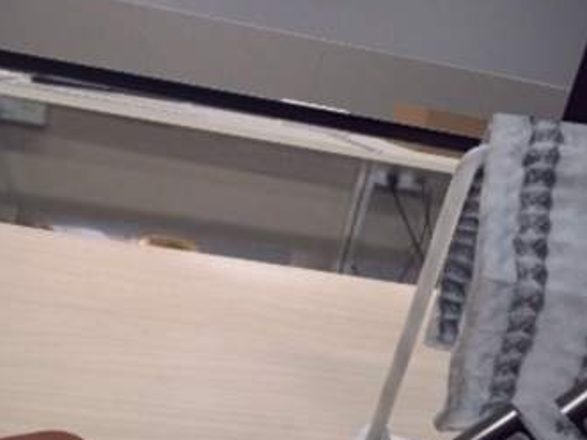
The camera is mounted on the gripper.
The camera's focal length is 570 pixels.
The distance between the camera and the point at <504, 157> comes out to 26.2 centimeters.
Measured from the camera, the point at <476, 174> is 28.9 centimeters away.
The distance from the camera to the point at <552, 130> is 26.6 centimeters.
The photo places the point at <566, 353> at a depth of 25.6 centimeters.
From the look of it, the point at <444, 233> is 27.8 centimeters from the camera.
